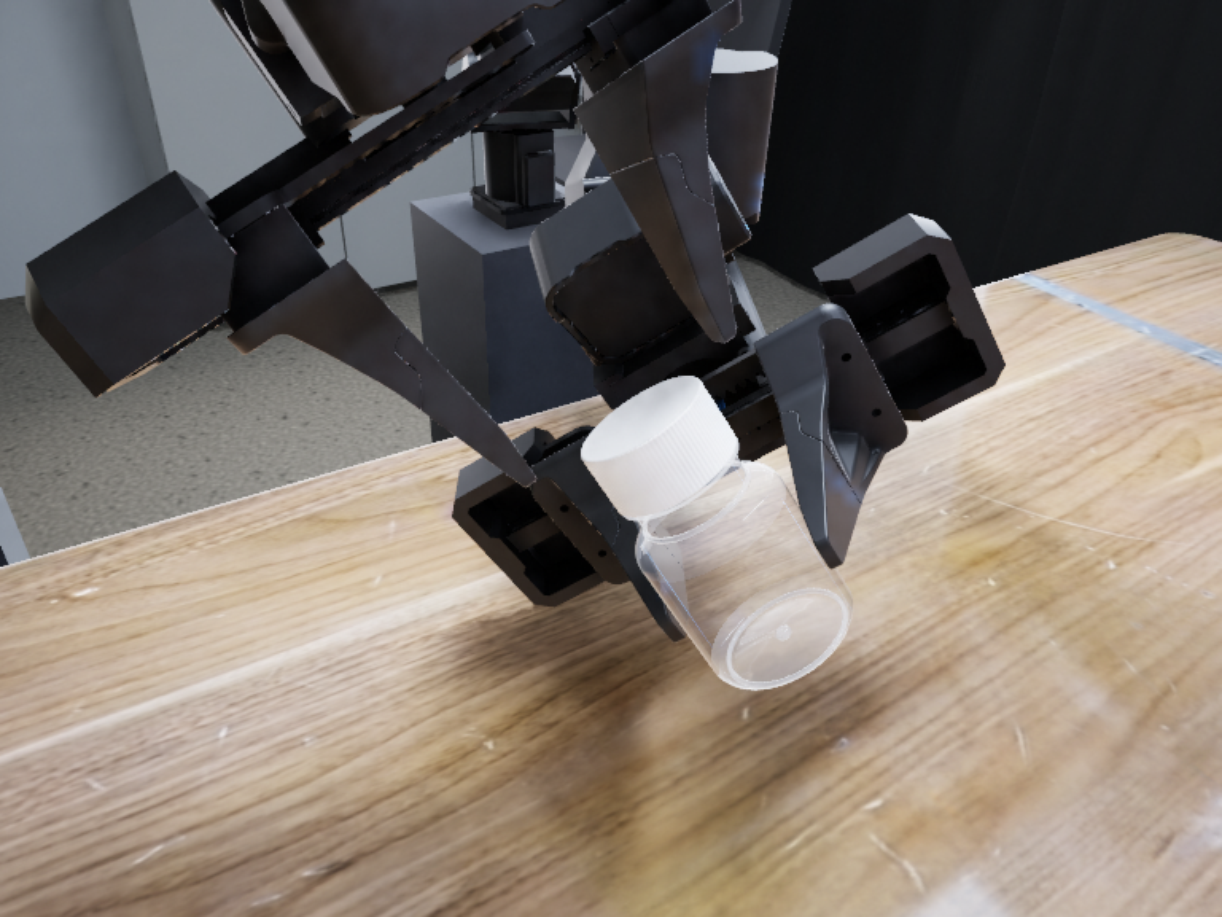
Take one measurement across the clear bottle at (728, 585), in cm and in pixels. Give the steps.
True span ~ 4.3 cm
Opposite edges: (678, 620), (809, 531)
Span in pixels = sqrt((809 - 678)**2 + (620 - 531)**2) = 158 px
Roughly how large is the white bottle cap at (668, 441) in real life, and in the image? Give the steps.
True span ~ 3.6 cm
Opposite edges: (600, 487), (717, 409)
Span in pixels = sqrt((717 - 600)**2 + (487 - 409)**2) = 141 px
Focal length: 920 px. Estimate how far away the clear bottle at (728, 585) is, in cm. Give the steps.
Depth = focal length * true span / span in pixels = 920 * 4.3 / 158 = 25.0 cm
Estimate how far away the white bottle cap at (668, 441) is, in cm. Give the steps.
Depth = focal length * true span / span in pixels = 920 * 3.6 / 141 = 23.5 cm
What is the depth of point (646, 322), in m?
0.313
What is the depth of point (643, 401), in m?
0.249
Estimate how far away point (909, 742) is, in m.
0.327
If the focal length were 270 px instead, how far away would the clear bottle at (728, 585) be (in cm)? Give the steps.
Depth = focal length * true span / span in pixels = 270 * 4.3 / 158 = 7.3 cm
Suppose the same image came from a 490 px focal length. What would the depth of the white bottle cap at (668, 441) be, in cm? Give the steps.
Depth = focal length * true span / span in pixels = 490 * 3.6 / 141 = 12.5 cm
